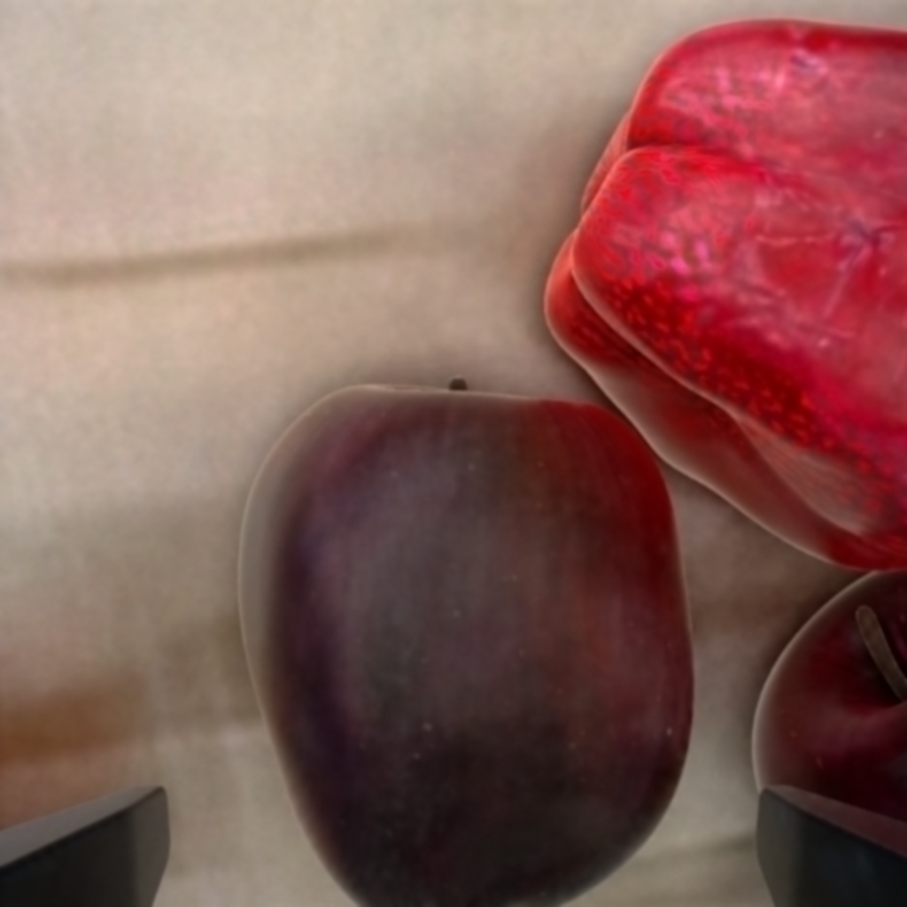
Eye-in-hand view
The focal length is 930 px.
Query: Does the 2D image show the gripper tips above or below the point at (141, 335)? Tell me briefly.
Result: The gripper tips appear below the point at (141, 335) in the 2D image.
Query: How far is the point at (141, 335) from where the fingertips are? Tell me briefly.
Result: 91 millimeters from the fingertips.
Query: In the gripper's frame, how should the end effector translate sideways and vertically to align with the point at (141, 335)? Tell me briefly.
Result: Move the gripper 54 millimeters left and 61 millimeters up.
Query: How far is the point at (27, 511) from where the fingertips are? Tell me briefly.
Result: 89 millimeters from the fingertips.
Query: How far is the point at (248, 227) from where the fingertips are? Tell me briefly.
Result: 97 millimeters from the fingertips.
